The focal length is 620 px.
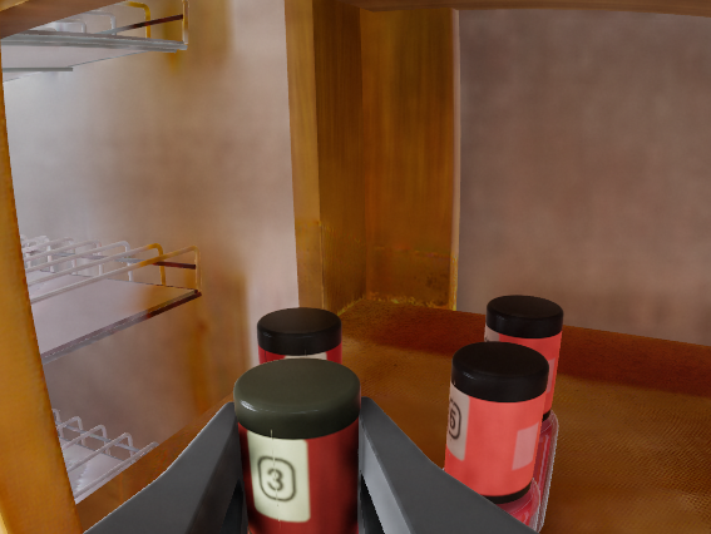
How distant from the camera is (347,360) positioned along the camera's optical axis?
31.6 cm

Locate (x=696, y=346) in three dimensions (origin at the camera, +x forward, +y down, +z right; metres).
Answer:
(0.327, 0.042, 0.202)

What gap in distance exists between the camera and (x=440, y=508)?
0.222 ft

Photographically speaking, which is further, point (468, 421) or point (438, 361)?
point (438, 361)

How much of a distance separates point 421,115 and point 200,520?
0.354 metres

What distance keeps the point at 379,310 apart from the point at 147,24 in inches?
9.01

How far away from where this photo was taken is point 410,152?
1.317ft

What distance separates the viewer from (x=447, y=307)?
16.31 inches

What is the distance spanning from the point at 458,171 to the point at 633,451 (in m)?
0.228

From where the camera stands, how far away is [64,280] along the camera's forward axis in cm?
40.5

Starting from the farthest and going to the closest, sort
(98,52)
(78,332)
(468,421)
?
(98,52)
(78,332)
(468,421)

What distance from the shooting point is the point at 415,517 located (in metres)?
0.066

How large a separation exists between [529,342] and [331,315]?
53mm

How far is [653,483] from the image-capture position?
0.665 ft

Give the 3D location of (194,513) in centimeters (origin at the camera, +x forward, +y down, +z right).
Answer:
(6.6, 2.8, -1.8)

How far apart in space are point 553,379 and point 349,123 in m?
0.247

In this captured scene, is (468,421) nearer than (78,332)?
Yes

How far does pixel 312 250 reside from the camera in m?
0.363

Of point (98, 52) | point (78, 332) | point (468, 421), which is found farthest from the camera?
point (98, 52)

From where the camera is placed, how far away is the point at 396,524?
0.231 feet

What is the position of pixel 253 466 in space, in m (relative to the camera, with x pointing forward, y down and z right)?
(0.100, 0.034, -0.017)
